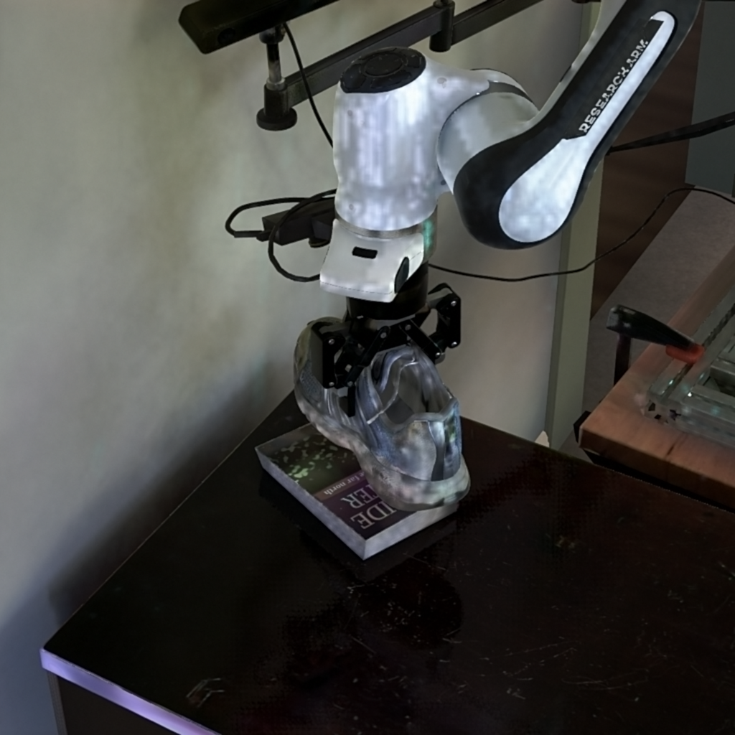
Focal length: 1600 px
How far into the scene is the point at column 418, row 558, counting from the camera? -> 5.0 feet
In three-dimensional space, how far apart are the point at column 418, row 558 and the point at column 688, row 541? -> 0.9 feet
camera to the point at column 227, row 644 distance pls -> 4.7 feet
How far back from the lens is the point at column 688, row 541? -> 5.1 feet
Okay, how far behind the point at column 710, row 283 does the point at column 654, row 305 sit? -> 4.2 feet
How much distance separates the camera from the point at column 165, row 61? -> 4.8 feet
